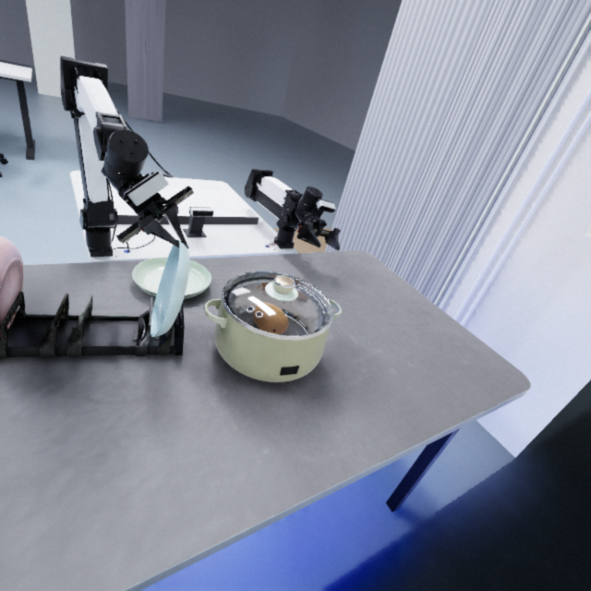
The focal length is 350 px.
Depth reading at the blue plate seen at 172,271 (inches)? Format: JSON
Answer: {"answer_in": 30.3}
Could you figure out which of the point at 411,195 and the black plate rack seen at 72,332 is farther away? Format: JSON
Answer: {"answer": "point at 411,195"}
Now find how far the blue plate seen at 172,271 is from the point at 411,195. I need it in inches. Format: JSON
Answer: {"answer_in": 66.0}
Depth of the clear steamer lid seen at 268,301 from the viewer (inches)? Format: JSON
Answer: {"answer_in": 27.1}
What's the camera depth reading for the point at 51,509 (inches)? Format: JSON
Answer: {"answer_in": 17.8}
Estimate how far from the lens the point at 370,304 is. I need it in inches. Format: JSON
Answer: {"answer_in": 43.2}
